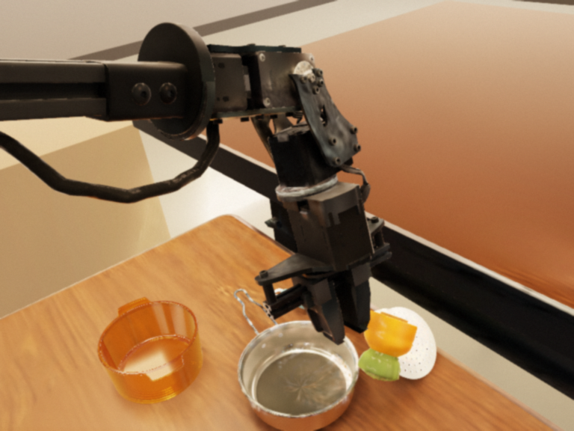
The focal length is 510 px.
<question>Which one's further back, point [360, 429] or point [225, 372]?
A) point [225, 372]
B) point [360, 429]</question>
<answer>A) point [225, 372]</answer>
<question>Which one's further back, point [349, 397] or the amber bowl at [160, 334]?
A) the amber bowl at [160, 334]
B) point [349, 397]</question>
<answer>A) the amber bowl at [160, 334]</answer>
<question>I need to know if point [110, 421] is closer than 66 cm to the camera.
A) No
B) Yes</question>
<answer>B) Yes</answer>
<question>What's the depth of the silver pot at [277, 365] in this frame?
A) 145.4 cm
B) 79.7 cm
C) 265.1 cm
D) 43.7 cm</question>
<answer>D) 43.7 cm</answer>
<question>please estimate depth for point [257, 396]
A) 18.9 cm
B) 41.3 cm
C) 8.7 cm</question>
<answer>B) 41.3 cm</answer>
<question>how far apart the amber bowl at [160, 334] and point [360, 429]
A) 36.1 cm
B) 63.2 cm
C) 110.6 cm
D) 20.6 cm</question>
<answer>D) 20.6 cm</answer>
